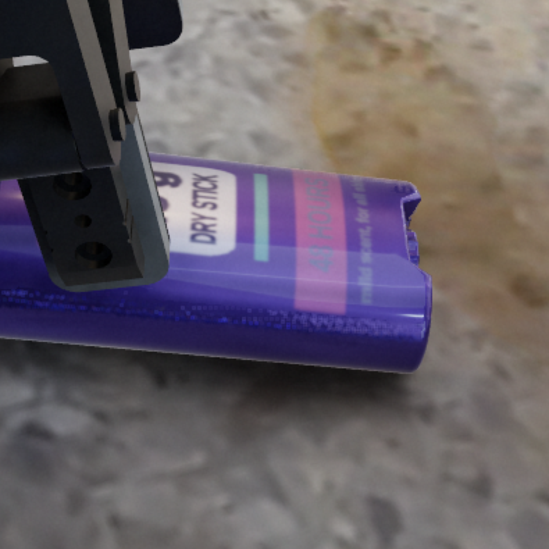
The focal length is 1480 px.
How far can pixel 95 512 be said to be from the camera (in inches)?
11.26

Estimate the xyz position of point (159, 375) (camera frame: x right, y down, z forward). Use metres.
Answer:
(-0.024, 0.021, 0.314)

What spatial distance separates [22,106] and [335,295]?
105 mm

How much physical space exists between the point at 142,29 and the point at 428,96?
4.19 inches

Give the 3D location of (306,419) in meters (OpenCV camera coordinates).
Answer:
(0.007, 0.030, 0.310)

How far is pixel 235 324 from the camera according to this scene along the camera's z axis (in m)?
0.30

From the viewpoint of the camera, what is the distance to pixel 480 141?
15.29 inches

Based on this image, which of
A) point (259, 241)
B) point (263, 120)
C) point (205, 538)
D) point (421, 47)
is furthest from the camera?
point (421, 47)

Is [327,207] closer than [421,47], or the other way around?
[327,207]

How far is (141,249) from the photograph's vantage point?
26.1cm

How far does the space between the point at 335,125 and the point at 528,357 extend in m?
0.09

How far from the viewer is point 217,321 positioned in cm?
30.1

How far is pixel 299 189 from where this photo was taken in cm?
32.2

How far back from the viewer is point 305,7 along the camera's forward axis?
1.393ft

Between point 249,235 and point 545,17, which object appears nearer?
point 249,235

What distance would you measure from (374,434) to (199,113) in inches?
4.39

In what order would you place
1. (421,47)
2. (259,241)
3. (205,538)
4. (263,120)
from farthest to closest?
(421,47), (263,120), (259,241), (205,538)

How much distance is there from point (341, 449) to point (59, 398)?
2.32 inches

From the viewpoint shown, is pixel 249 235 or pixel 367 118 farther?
pixel 367 118

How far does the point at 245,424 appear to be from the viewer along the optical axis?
1.007 feet

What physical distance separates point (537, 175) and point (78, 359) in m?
0.14

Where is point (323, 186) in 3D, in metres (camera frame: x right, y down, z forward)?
(0.011, -0.019, 0.325)

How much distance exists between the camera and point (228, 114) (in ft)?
1.26
